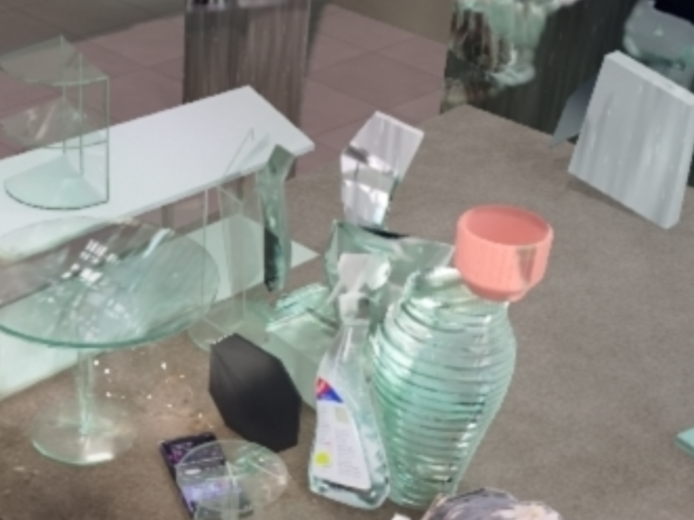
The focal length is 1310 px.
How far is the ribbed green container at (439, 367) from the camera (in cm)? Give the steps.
Actual size ≈ 35.7 cm
Opposite edges: (397, 503), (490, 205)
Apparent size = √((490 − 397)² + (503 − 205)²) = 312 px
Distance from the camera = focal length × actual size ÷ apparent size = 1310 × 35.7 ÷ 312 = 149.9 cm
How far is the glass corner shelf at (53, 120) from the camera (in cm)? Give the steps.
Actual size ≈ 22.3 cm
Opposite edges: (53, 37), (53, 209)
Apparent size = 209 − 37 = 172 px
Distance from the camera = focal length × actual size ÷ apparent size = 1310 × 22.3 ÷ 172 = 169.8 cm
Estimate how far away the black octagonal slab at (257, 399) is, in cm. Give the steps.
Actual size ≈ 15.1 cm
Opposite edges: (226, 337), (282, 450)
Apparent size = √((282 − 226)² + (450 − 337)²) = 126 px
Distance from the camera = focal length × actual size ÷ apparent size = 1310 × 15.1 ÷ 126 = 157.0 cm
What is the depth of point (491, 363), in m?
1.398
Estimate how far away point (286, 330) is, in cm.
169.9
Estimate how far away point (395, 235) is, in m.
1.629
